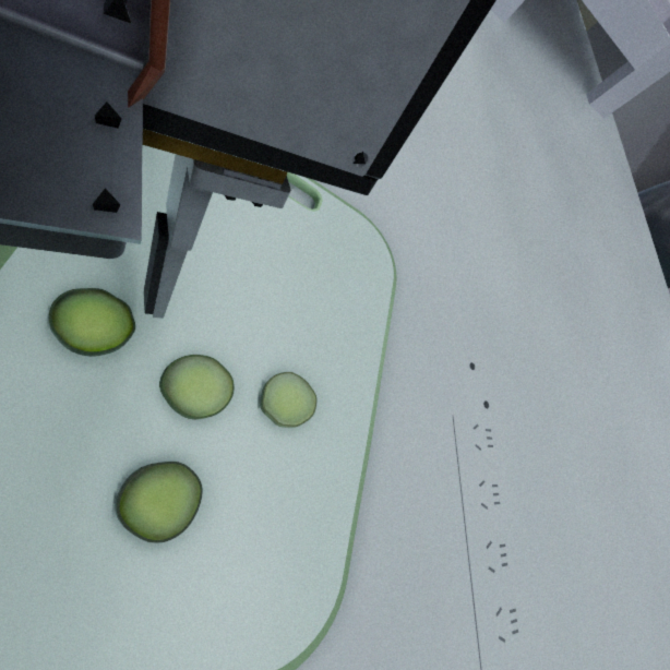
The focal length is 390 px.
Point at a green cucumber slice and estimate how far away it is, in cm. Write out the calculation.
Location: (75, 310)
Edges: (92, 288), (92, 356)
Size in the image = 356 - 288 = 68 px
True size ≈ 3.2 cm
Distance = focal length · true size / size in the image = 390 · 3.2 / 68 = 18.4 cm
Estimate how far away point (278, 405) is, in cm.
20.9
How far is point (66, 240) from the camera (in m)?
0.072
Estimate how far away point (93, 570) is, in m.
0.152
